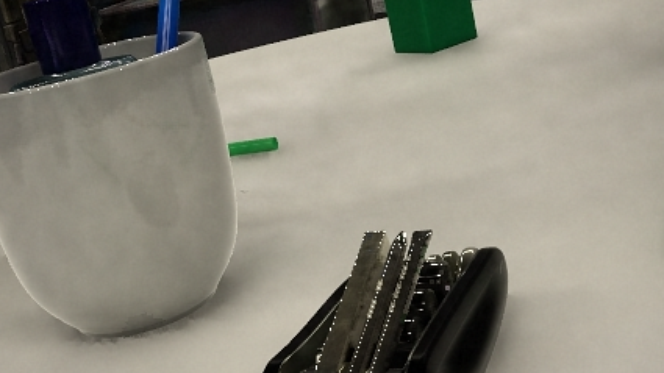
Quick one: depth of the green cube near (449, 10) (centimetres)? Just the number. 76.0
Given 81 centimeters, is the white mug near (158, 191) nearer the camera than that? yes
What is the depth value of the point at (99, 314) (centimetres)? Just the number. 34.0
The point at (344, 74) is how far from the camera (centimetres)? Just the number. 75.8
What distance is there between the point at (99, 314) and the green cube near (449, 10) (centimetres)? Just the number. 48.9
